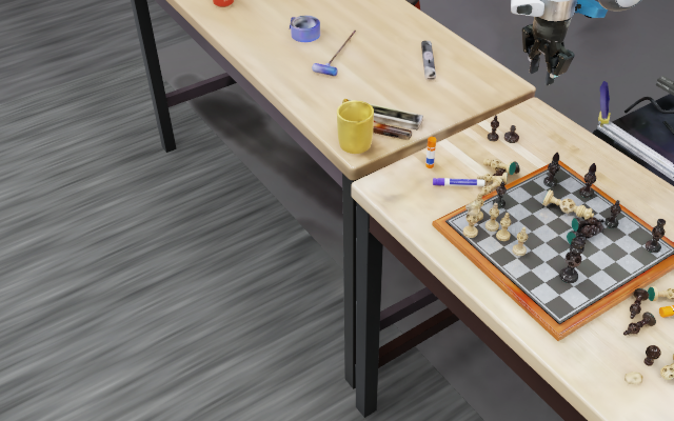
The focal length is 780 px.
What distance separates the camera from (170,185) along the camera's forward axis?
3211mm

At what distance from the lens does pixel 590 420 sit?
1370 millimetres

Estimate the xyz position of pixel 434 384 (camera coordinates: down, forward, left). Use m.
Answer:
(0.559, 2.489, -0.312)

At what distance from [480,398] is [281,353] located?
0.663 m

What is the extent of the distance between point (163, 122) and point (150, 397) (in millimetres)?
1256

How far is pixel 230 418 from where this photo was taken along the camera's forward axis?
241.0 centimetres

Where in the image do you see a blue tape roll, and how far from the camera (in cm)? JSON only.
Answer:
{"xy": [308, 29], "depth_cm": 221.3}

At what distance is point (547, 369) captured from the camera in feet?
4.656

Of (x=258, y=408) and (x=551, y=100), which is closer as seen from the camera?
(x=258, y=408)

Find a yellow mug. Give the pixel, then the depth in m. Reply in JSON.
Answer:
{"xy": [349, 126], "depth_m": 1.809}

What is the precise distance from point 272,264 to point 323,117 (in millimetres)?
1025

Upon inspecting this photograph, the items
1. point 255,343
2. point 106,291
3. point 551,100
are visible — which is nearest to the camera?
point 255,343

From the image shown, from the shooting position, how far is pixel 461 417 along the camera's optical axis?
7.877 ft

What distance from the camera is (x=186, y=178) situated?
3.243 m

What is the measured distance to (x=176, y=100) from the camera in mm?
3245

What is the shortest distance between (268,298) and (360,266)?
873 mm

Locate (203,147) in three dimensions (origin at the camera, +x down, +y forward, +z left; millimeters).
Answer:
(-274, 3390, 582)

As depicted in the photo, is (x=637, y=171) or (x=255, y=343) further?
(x=255, y=343)

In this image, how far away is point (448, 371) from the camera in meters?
2.524
